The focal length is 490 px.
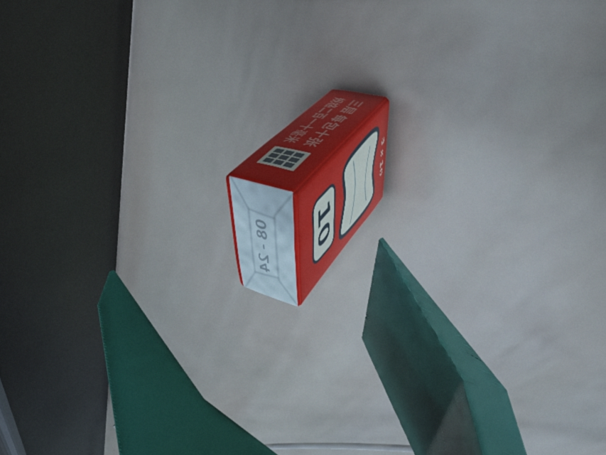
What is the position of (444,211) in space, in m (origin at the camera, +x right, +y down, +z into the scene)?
(0.062, -0.007, 0.218)

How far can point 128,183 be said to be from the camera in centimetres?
32.1

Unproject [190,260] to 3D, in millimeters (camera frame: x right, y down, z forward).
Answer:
(-78, 23, 338)

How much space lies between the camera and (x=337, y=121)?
18.3cm

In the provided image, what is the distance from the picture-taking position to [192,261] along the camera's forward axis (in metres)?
0.337

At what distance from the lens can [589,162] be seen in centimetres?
17.7

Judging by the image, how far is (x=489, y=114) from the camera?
18.4 centimetres

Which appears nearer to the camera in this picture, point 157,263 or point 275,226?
point 275,226

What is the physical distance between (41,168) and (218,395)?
0.884 feet

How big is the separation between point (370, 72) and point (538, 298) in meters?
0.123

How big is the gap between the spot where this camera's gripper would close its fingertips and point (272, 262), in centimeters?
4.3

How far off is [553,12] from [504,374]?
17.6cm

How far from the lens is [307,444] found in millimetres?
356

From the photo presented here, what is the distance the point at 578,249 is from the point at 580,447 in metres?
0.127

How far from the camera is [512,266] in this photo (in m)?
0.217

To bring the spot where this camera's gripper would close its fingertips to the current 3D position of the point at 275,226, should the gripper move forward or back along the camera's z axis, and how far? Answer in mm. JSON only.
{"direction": "forward", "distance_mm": 30}

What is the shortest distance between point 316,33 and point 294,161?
6.8cm

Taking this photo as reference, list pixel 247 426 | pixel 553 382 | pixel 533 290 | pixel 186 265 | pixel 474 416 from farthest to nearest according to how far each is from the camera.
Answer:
pixel 247 426, pixel 186 265, pixel 553 382, pixel 533 290, pixel 474 416

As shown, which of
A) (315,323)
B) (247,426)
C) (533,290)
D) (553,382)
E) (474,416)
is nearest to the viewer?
(474,416)

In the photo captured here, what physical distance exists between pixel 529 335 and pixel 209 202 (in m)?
0.184

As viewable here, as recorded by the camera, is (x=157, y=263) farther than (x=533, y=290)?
Yes

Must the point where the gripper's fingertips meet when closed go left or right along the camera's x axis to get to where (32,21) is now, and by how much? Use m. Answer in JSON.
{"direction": "left", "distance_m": 0.111}

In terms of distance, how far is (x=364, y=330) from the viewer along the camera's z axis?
0.135 meters

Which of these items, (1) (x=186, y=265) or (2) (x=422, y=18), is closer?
(2) (x=422, y=18)

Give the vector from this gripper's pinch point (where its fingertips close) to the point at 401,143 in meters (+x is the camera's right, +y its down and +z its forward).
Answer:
(0.038, -0.050, 0.079)

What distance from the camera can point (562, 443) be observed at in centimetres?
26.4

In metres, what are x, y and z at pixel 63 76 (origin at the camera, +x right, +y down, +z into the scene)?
(-0.111, -0.070, 0.225)
